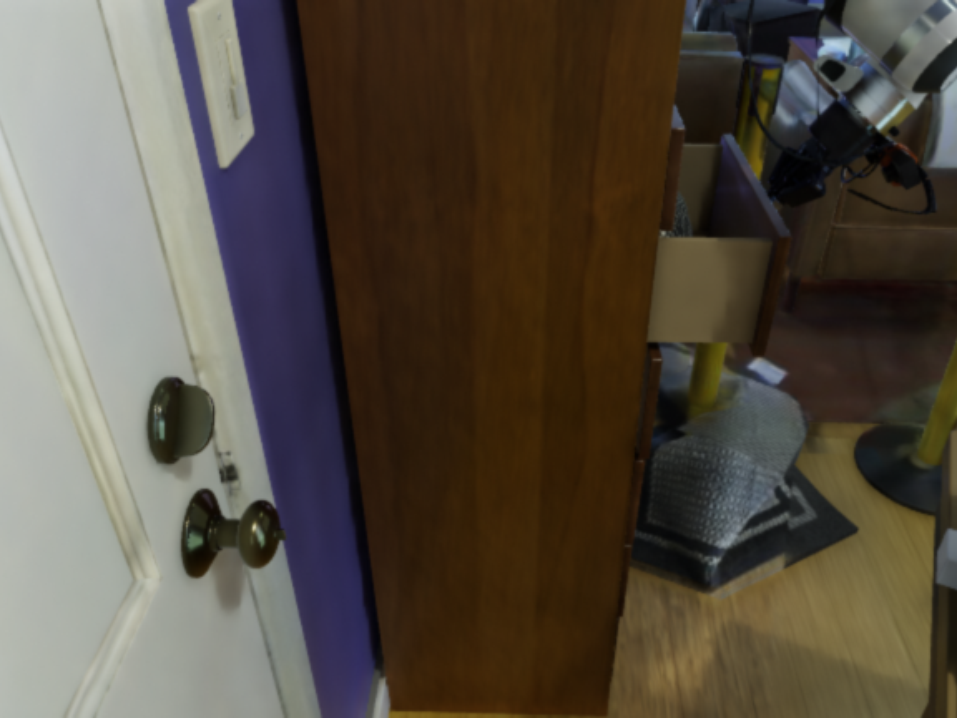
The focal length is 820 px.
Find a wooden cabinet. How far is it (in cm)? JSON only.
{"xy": [467, 499], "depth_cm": 119.5}
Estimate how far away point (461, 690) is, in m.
1.463
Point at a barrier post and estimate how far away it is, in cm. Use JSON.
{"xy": [903, 446], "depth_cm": 209.7}
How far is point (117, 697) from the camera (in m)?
0.525
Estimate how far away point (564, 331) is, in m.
1.029
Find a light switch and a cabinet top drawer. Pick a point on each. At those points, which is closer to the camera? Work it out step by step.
Light switch: at (216, 44), depth ≈ 64.1 cm
Cabinet top drawer: at (677, 128), depth ≈ 88.9 cm
Comparison: 64.1 < 88.9
Closer to the camera: light switch
